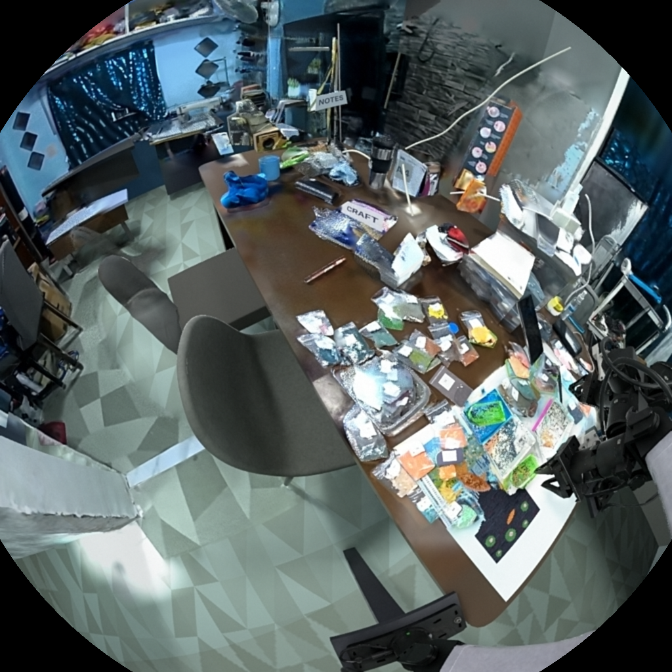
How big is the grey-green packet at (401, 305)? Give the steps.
Physical span ≈ 12.5 cm
Edges: (376, 293), (425, 316)
Span in the image = √((425 − 376)² + (316 − 293)²) = 54 px
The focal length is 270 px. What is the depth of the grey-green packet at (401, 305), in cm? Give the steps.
Depth = focal length × physical span / span in the image = 270 × 12.5 / 54 = 62.5 cm
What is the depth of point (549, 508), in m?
0.355
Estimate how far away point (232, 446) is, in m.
0.517
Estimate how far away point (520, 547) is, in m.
0.318
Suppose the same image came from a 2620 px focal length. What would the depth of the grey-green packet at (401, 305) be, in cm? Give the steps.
Depth = focal length × physical span / span in the image = 2620 × 12.5 / 54 = 606.5 cm
